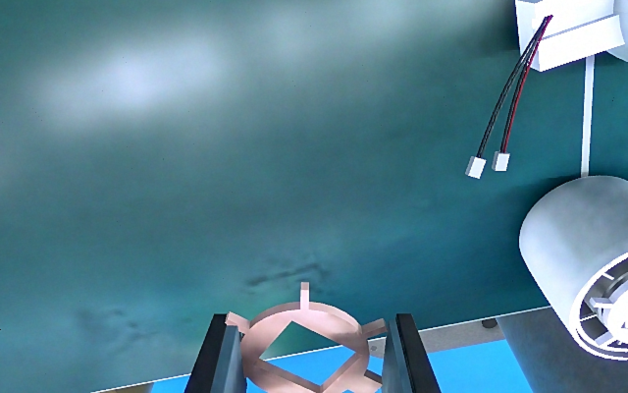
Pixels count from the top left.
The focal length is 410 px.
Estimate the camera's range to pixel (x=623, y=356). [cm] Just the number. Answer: 16.8
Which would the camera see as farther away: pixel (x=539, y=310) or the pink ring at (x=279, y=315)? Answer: pixel (x=539, y=310)
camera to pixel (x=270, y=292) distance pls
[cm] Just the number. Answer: 22.1
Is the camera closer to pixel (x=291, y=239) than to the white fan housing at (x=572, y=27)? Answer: no
